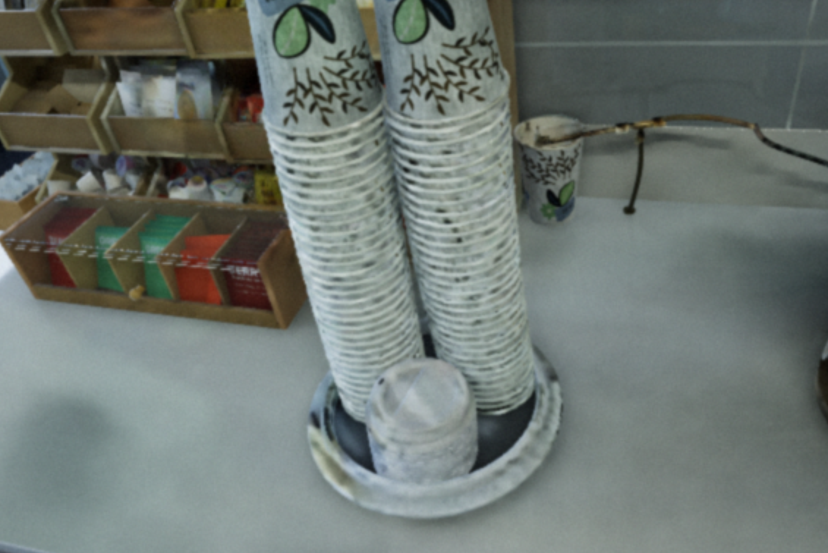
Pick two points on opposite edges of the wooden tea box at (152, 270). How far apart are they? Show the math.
True size ≈ 14.4 cm
Edges: (149, 313), (158, 196)
Size in the image = √((158 − 149)² + (313 − 196)²) = 117 px
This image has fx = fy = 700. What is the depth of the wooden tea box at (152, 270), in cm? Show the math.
Depth = focal length × true size / size in the image = 700 × 14.4 / 117 = 86.2 cm
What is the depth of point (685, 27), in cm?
77.3
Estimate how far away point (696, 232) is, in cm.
85.4
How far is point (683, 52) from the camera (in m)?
0.790
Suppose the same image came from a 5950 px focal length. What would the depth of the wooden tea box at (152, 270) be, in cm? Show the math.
Depth = focal length × true size / size in the image = 5950 × 14.4 / 117 = 732.3 cm
